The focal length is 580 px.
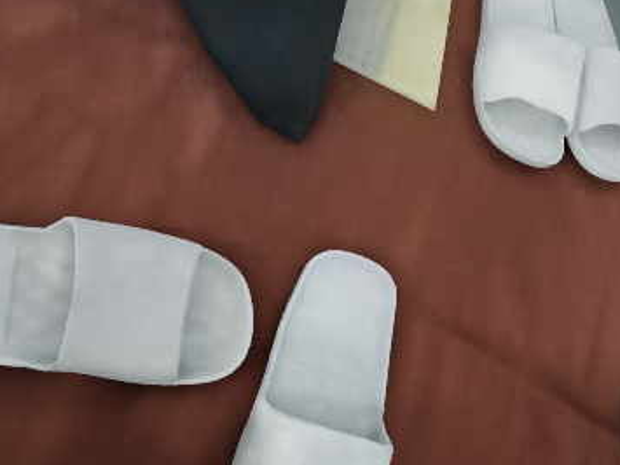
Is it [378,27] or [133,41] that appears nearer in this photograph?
[133,41]

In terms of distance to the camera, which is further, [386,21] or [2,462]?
[386,21]

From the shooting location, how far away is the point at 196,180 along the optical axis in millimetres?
433

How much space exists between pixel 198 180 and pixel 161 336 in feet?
0.42

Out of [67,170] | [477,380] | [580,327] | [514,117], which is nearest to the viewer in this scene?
[67,170]

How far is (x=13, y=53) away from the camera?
1.363 ft

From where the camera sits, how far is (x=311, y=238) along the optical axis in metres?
0.45

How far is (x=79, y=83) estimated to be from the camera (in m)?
0.42

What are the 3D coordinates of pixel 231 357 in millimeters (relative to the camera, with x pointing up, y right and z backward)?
(-82, -51, -392)

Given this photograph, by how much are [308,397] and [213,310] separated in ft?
0.29

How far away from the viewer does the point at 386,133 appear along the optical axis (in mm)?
509

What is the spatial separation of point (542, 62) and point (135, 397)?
457 mm

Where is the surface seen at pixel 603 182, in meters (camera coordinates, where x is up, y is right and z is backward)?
(0.052, 0.306, -0.591)

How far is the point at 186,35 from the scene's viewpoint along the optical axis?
46.8 centimetres

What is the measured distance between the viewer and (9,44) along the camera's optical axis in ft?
1.37

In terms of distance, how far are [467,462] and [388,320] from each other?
0.12 metres

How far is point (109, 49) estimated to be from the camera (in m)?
0.44
